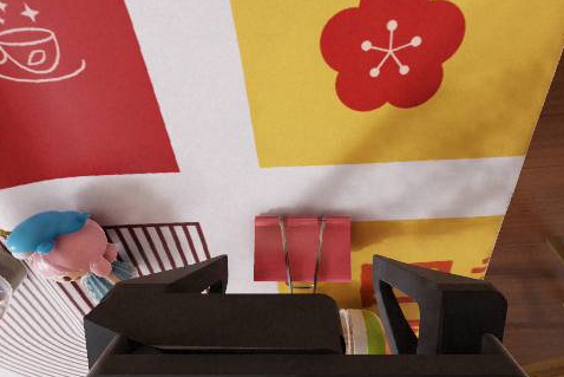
gripper tip distance to the spot at pixel (359, 222) ... 3.9 cm.
lateral correction for the spot at pixel (111, 234) ... 10.6 cm to the left.
Cam view up-or-down from the tool axis for the spot at pixel (111, 234) ... Up.
the spot at pixel (425, 225) lateral displacement from the gripper axis ... 6.8 cm to the right.
